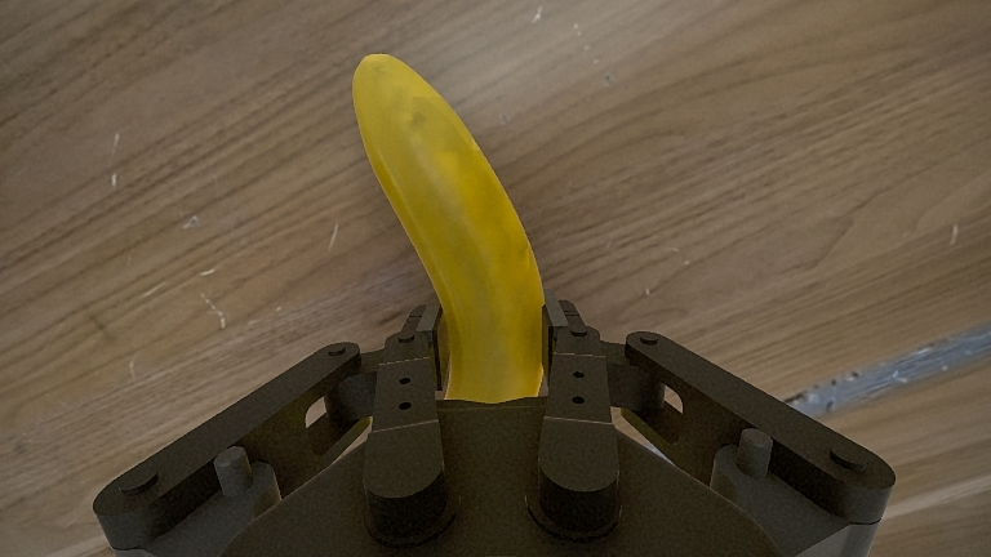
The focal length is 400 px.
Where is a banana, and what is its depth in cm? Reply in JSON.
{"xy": [481, 293], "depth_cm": 12.4}
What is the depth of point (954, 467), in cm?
22.6
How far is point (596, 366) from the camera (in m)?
0.089
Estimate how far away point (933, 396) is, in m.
0.212
